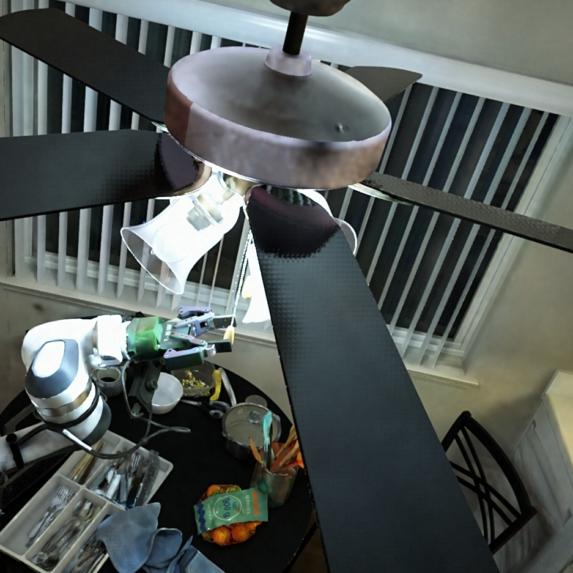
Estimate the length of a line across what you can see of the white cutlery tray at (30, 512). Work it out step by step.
True size: about 20.7 cm
Edges: (38, 490), (89, 537)
Size in pixels = sqrt((89 - 38)^2 + (537 - 490)^2) = 69 px
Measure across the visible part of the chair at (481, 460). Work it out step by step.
True size: about 45.1 cm
Edges: (460, 414), (515, 534)
Size in pixels = sqrt((515 - 460)^2 + (534 - 414)^2) = 132 px
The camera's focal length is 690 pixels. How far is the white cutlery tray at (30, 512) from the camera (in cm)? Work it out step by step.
Distance = focal length * true size / size in pixels = 690 * 20.7 / 69 = 207.0 cm
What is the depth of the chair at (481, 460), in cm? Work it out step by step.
Distance = focal length * true size / size in pixels = 690 * 45.1 / 132 = 235.8 cm
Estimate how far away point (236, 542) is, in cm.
204.9
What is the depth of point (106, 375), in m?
2.50
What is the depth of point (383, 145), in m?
0.86
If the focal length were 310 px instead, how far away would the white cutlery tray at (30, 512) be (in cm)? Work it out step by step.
Distance = focal length * true size / size in pixels = 310 * 20.7 / 69 = 93.0 cm
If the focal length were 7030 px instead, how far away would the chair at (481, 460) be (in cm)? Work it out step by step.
Distance = focal length * true size / size in pixels = 7030 * 45.1 / 132 = 2401.9 cm
